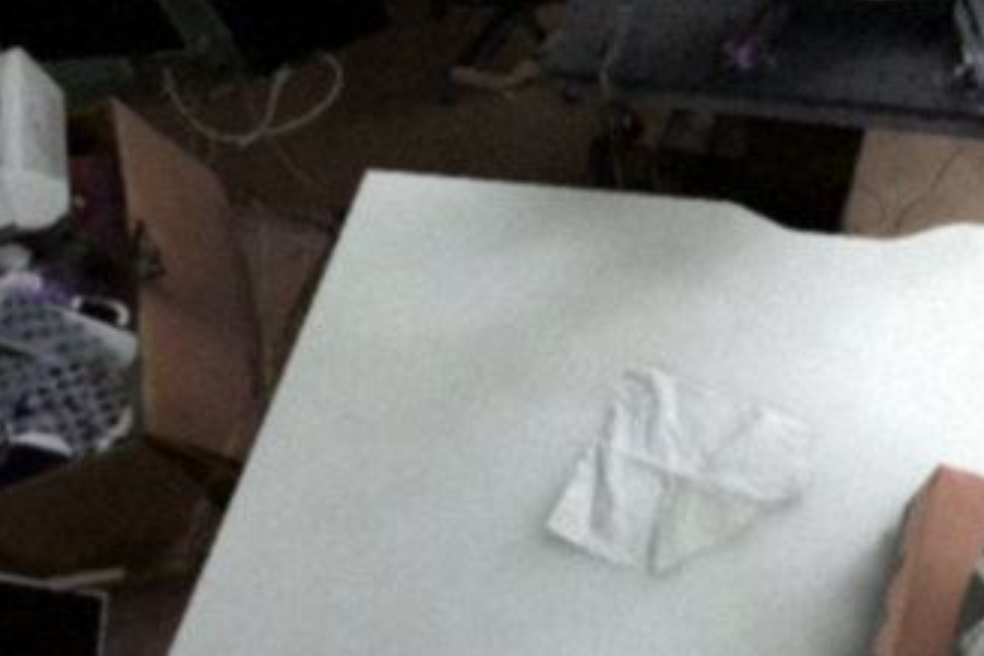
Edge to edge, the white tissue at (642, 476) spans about 7.4 in.
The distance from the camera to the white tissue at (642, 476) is 30.8 in.
